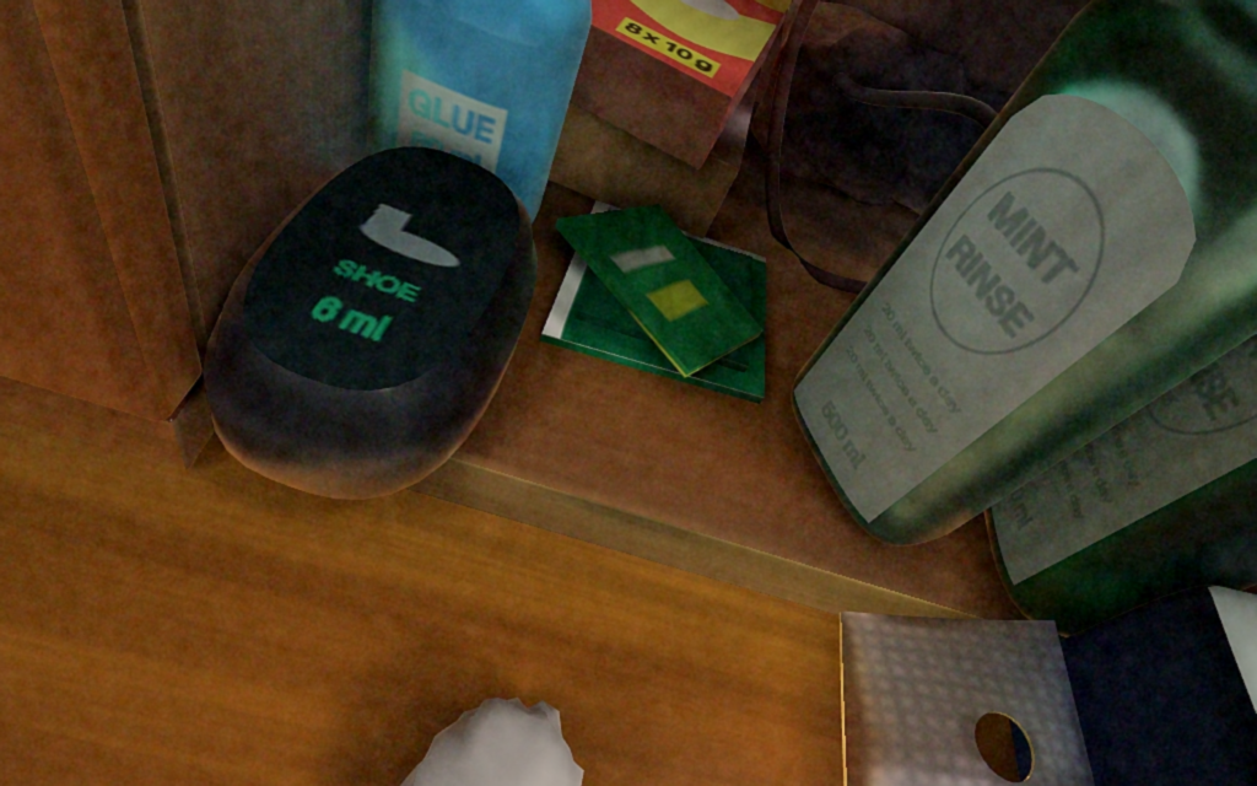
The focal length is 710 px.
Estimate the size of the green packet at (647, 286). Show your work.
Actual span ≈ 8.1 cm
Endpoints: (569, 264), (765, 320)
Span in the image = √((765 - 569)² + (320 - 264)²) = 204 px
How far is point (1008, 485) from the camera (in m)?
0.204
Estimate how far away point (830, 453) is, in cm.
23.8
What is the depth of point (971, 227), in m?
0.184
